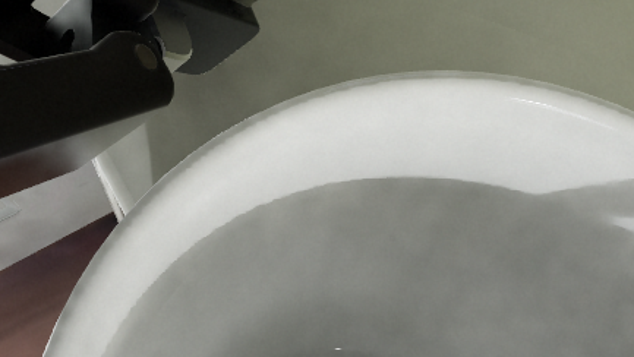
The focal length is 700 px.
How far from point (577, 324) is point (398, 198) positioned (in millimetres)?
38

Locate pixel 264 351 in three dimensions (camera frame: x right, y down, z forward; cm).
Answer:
(-1.3, 4.1, 16.5)

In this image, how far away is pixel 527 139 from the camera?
0.092m

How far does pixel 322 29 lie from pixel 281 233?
0.117 m

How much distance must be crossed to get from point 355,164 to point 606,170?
0.032m

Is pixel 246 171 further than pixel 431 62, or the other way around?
pixel 431 62

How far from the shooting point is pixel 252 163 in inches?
3.26

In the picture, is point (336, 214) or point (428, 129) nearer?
point (428, 129)

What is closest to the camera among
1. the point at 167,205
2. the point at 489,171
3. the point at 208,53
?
the point at 167,205

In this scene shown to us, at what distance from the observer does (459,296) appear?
0.468 ft

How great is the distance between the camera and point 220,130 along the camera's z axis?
202 mm

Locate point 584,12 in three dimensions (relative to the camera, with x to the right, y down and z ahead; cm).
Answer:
(8.3, -5.2, 23.3)

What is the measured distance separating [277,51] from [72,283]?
0.886 meters

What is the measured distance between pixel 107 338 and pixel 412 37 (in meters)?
0.165

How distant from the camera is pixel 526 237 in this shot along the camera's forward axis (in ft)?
0.378

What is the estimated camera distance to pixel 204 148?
77 mm

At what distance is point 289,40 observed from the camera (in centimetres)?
21.6

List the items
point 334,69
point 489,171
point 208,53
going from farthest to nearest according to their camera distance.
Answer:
1. point 334,69
2. point 208,53
3. point 489,171

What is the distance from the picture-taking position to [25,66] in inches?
3.64

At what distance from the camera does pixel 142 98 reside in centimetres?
11.1

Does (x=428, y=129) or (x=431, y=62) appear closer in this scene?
(x=428, y=129)

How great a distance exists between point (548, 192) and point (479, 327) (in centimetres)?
5.3

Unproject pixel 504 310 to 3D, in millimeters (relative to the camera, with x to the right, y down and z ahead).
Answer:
(35, 25, 137)
